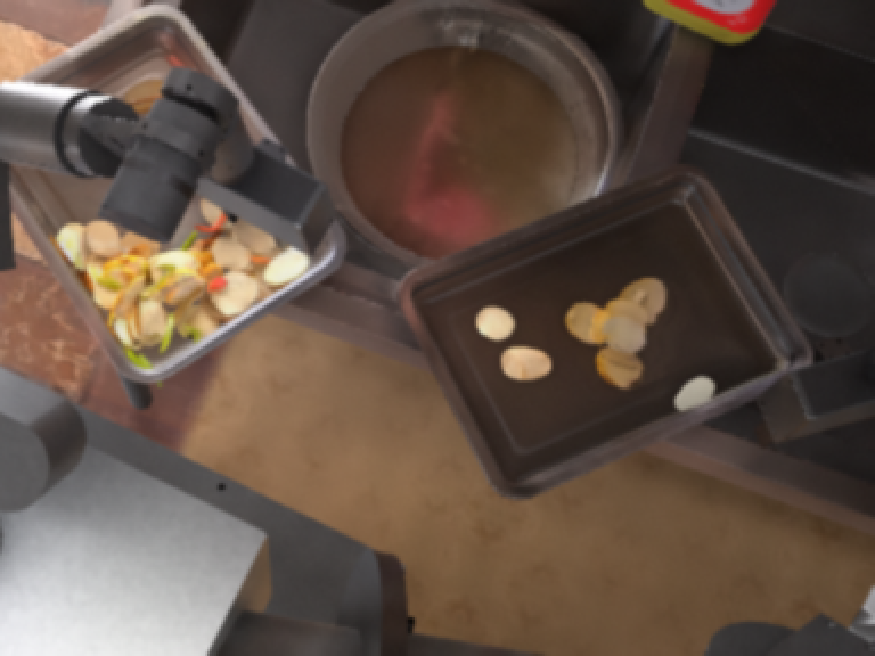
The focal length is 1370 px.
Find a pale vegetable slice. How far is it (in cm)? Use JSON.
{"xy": [153, 274], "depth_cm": 134.6}
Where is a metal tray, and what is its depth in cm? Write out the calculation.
Pixel: (586, 244)
Edges: (444, 396), (758, 258)
Span in the image = √((758 − 444)² + (396 − 258)²) = 343 px
Actual span ≈ 34.9 cm
Distance = focal length × actual span ÷ span in the image = 1370 × 34.9 ÷ 343 = 139.4 cm
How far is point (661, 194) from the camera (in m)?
1.398
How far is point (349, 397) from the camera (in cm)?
222.5
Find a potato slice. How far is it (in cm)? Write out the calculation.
Pixel: (655, 297)
Edges: (631, 282), (665, 311)
Span in the image = √((665 − 631)² + (311 − 282)²) = 45 px
Actual span ≈ 4.4 cm
Distance = focal length × actual span ÷ span in the image = 1370 × 4.4 ÷ 45 = 134.0 cm
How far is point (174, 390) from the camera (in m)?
2.222
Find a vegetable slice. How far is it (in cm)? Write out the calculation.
Pixel: (532, 363)
Edges: (501, 363), (550, 363)
Span in the image = 550 − 501 = 49 px
Actual span ≈ 4.9 cm
Distance = focal length × actual span ÷ span in the image = 1370 × 4.9 ÷ 49 = 137.0 cm
